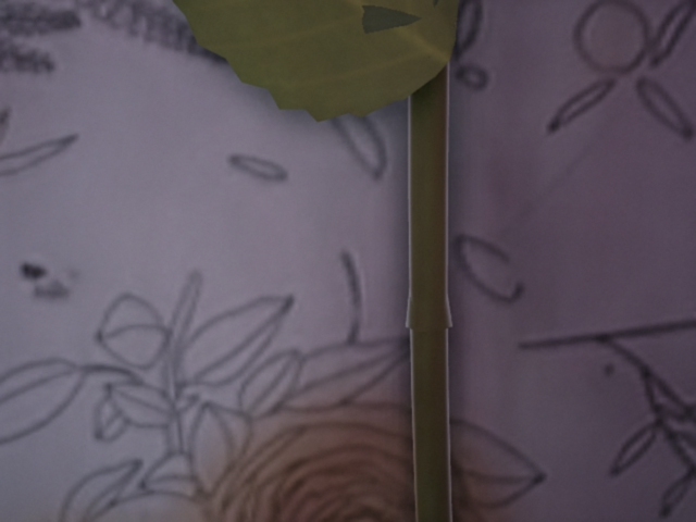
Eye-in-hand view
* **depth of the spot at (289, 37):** 0.080 meters
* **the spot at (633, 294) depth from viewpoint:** 0.098 meters
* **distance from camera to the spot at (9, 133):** 0.098 meters
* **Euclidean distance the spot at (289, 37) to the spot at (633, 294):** 0.055 meters
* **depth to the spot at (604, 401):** 0.099 meters
